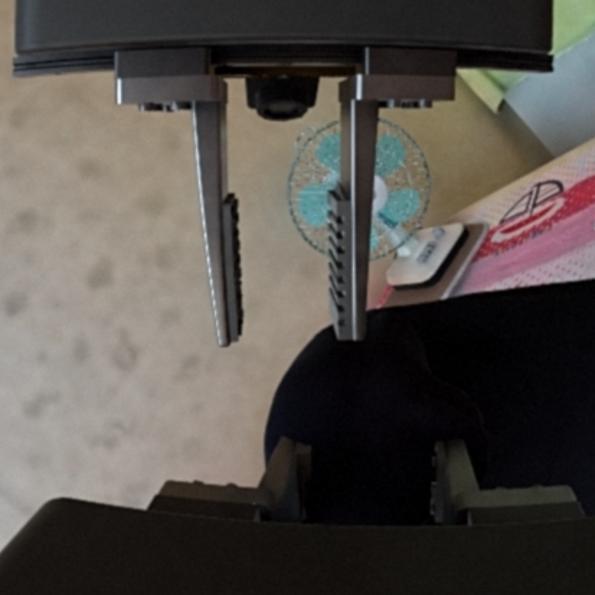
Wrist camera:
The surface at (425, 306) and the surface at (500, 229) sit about 109 cm from each other.
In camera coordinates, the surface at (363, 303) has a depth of 16 cm.
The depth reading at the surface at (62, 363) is 114 cm.
